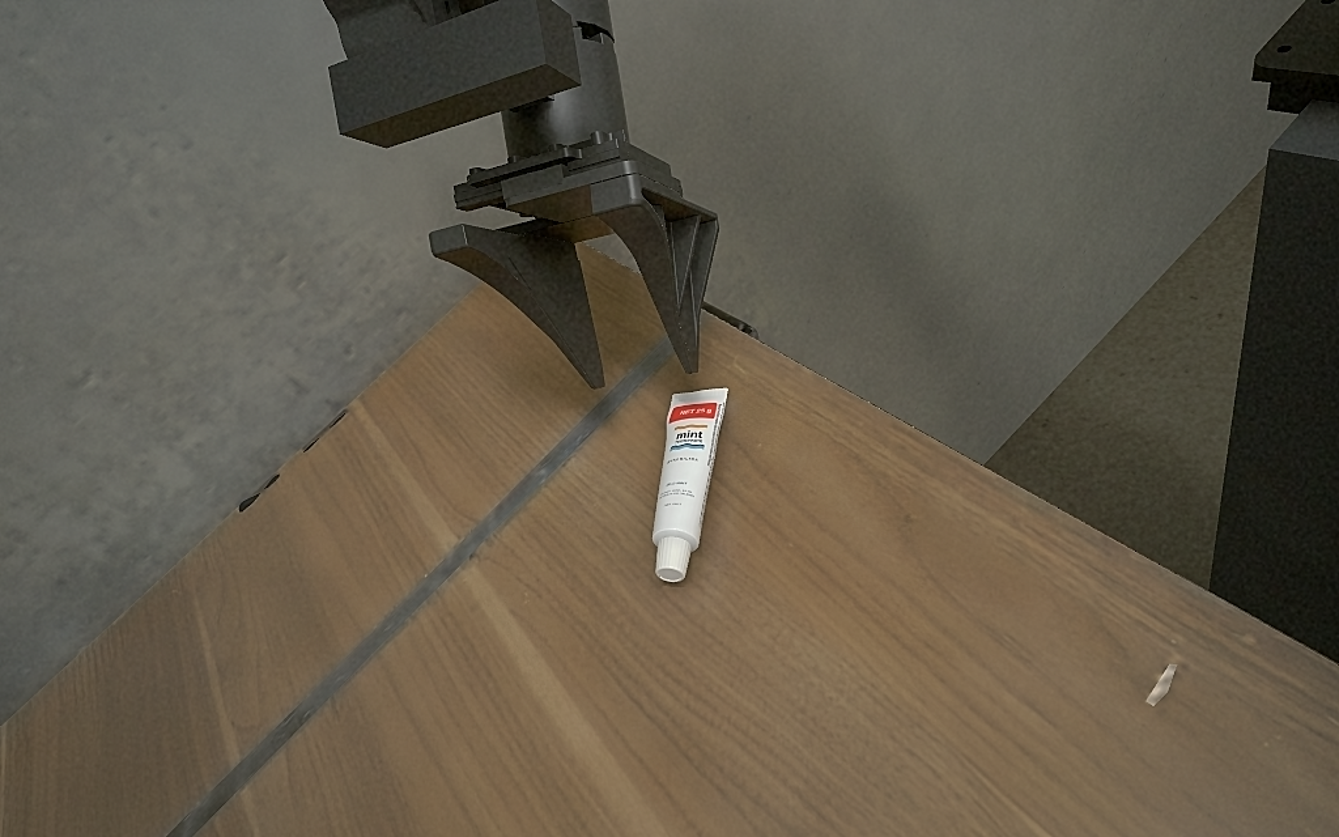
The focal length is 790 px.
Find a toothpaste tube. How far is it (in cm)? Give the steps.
Position in the image: (684, 491)
Edges: (663, 461), (712, 471)
Size in the image = sqrt((712 - 663)^2 + (471 - 461)^2) = 50 px
Actual size: about 2.7 cm
Distance from the camera = focal length * actual size / size in the image = 790 * 2.7 / 50 = 42.7 cm
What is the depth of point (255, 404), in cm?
59.9
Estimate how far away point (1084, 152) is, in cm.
107.6
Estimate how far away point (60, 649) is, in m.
0.598
